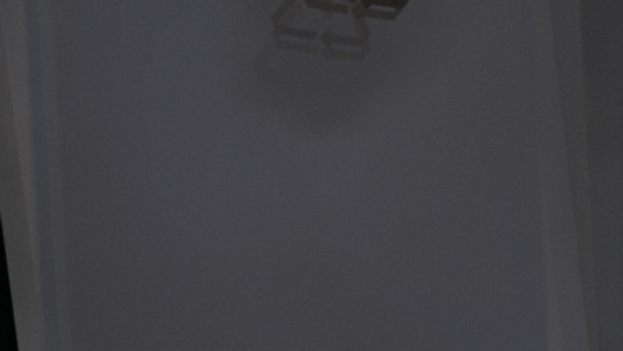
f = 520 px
Operator: Quick one: depth of the point at (9, 54)? (Unit: cm)
Robot: approx. 11.0 cm
Operator: Work out how far the point at (9, 54) is from the point at (4, 141). (Unit: cm)
Robot: approx. 1.8 cm
Operator: how far is the point at (33, 255) from the point at (18, 1) in real life
(Unit: cm)
Robot: approx. 5.4 cm
Operator: Can you tell how far the point at (5, 176) is from the camera? (Unit: cm)
Robot: approx. 11.2 cm
